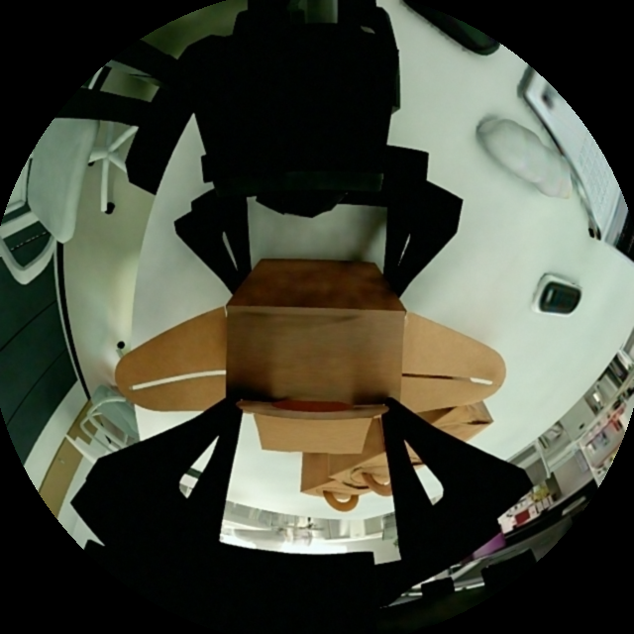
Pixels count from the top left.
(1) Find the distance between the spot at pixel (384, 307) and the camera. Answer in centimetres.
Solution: 11.4
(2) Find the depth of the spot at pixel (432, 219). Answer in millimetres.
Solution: 87
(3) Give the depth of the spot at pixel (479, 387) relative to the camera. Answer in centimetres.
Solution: 13.1
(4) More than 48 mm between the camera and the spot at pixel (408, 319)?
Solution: yes
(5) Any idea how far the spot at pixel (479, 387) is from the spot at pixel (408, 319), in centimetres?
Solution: 8.8
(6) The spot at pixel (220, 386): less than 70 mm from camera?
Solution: no
